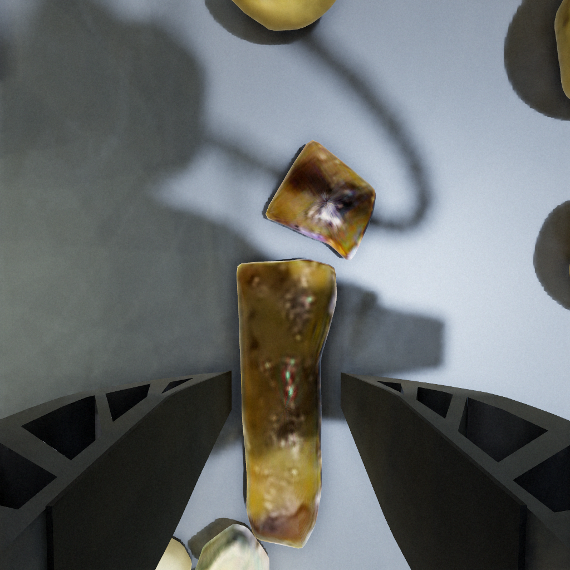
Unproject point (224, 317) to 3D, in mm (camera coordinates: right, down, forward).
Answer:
(-18, 10, 105)

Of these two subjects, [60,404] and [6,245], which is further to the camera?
[6,245]

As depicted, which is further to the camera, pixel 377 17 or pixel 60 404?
pixel 377 17

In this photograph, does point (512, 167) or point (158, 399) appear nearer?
point (158, 399)

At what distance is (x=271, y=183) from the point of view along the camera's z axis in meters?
0.102

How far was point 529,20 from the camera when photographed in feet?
0.321

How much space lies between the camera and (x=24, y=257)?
10.4 centimetres

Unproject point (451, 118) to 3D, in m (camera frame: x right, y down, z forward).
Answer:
(0.048, -0.048, 0.100)

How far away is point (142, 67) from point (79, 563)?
11.3cm

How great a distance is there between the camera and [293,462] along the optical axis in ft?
0.317

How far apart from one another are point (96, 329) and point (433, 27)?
0.132 meters

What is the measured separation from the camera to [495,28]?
98mm

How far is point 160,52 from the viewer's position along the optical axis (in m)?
0.099

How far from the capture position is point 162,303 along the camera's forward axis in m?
0.105

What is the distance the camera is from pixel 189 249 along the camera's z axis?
0.104 m

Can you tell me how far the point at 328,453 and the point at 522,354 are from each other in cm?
6.7

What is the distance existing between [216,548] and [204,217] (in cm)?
9.8
